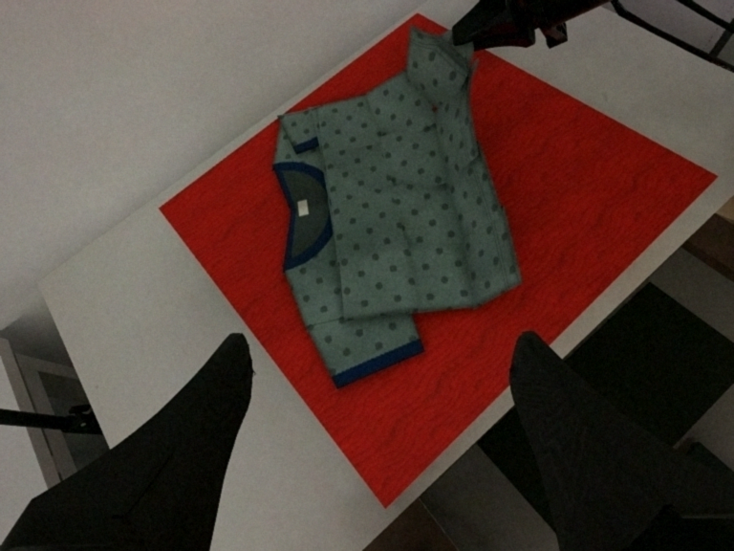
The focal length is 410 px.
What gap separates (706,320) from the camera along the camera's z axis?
19.69 inches

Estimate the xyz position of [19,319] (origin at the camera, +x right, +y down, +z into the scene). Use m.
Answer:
(-0.574, 0.072, 0.677)

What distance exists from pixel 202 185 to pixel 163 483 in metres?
0.547

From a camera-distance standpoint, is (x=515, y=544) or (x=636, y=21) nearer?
(x=636, y=21)

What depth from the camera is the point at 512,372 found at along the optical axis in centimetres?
14.0

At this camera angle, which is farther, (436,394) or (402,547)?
(402,547)

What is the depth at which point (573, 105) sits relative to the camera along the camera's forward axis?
1.705 ft

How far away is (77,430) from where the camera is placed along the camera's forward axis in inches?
23.69

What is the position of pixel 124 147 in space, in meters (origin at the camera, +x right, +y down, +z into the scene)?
(-0.355, -0.187, 0.599)

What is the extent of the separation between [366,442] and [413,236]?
0.742 ft

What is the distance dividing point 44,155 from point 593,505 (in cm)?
68.6

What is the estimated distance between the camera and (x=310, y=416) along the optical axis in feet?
1.619

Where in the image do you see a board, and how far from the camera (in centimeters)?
(587, 219), 45.3 centimeters

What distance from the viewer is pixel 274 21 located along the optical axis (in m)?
0.616

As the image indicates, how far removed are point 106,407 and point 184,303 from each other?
0.541 ft

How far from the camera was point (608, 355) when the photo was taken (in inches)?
19.65

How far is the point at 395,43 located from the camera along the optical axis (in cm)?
62.3

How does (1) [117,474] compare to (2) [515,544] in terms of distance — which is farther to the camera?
(2) [515,544]
